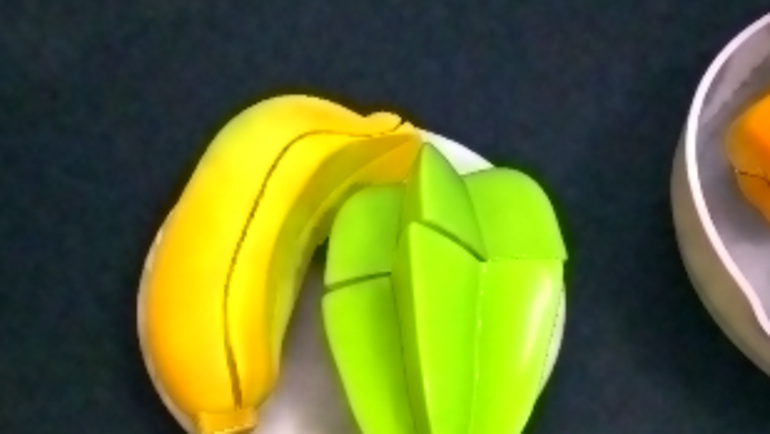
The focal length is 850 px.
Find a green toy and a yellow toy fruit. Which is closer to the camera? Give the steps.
Green toy: pixel (437, 380), depth ~ 14.8 cm
Yellow toy fruit: pixel (242, 208), depth ~ 18.0 cm
Comparison: 14.8 < 18.0
Closer to the camera: green toy
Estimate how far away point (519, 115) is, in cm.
23.7
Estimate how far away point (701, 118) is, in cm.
20.7
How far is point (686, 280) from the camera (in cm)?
20.7
